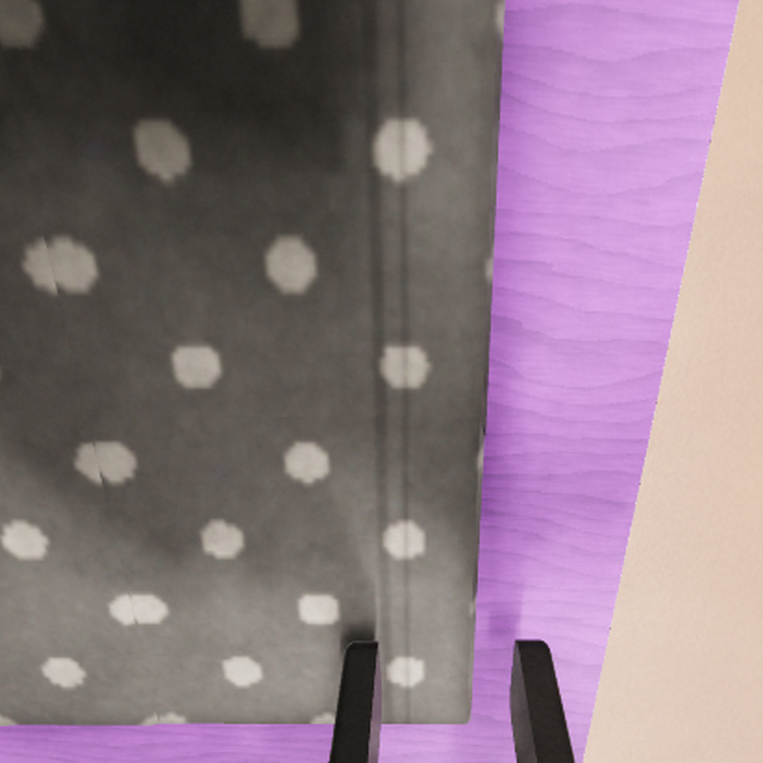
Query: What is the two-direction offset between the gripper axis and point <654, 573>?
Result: 9.9 cm right, 9.5 cm down
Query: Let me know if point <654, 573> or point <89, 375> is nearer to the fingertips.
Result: Point <89, 375>
